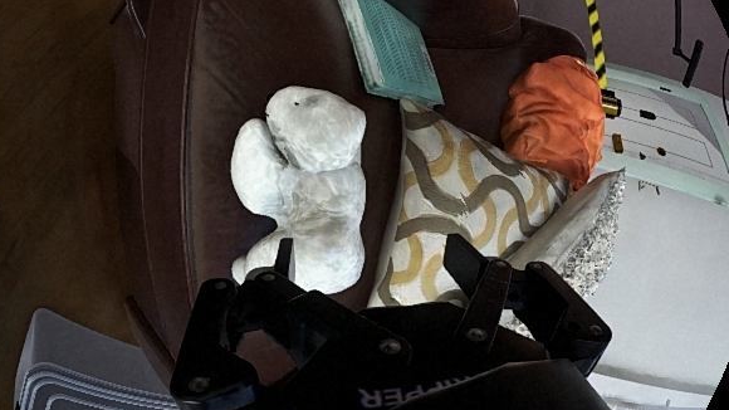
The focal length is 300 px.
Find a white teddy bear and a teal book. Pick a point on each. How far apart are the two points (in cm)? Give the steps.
White teddy bear: at (290, 160), depth ≈ 20.6 cm
Teal book: at (377, 49), depth ≈ 30.4 cm
Offset in the image plane ≈ 16.3 cm
Depth offset = 30.4 - 20.6 = 9.8 cm
Total distance = sqrt(offset in the image plane^2 + depth offset^2) = sqrt(16.3^2 + 9.8^2) = 19.0 cm
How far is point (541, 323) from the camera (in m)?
0.096
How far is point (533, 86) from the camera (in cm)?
47.6
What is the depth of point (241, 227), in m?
0.256
